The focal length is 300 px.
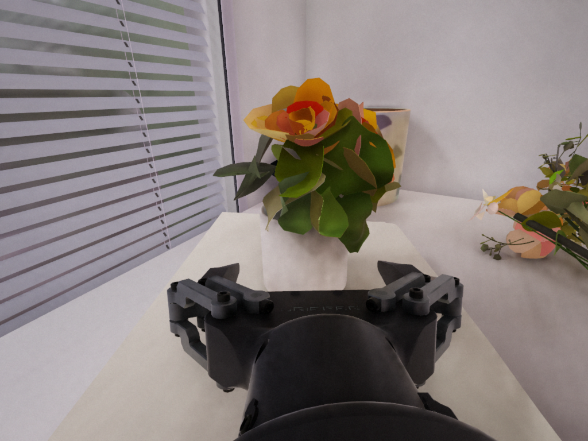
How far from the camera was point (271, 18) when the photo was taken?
1.948 ft

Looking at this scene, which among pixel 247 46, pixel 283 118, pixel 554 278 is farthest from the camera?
pixel 247 46

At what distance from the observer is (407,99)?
2.181 ft

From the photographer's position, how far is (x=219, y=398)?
0.158 metres

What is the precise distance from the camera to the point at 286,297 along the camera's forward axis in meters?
0.136

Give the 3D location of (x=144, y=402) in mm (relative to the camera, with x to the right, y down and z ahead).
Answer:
(-80, 98, 159)

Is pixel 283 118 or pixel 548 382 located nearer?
pixel 283 118

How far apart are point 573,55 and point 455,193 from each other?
0.996 feet

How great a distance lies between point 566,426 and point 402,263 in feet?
0.523

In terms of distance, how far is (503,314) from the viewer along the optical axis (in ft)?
1.059

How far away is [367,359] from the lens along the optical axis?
7.0 centimetres

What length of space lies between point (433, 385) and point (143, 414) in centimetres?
15.4

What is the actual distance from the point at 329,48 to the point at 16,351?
30.25 inches

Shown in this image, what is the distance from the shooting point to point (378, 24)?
64.1 cm

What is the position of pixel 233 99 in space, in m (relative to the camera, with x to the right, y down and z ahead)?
(-0.109, -0.219, 0.534)

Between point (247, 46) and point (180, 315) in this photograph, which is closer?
point (180, 315)

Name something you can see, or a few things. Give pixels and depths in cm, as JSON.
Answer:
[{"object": "orange flowers", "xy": [327, 135], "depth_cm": 17.7}]

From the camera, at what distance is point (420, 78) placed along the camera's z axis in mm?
639
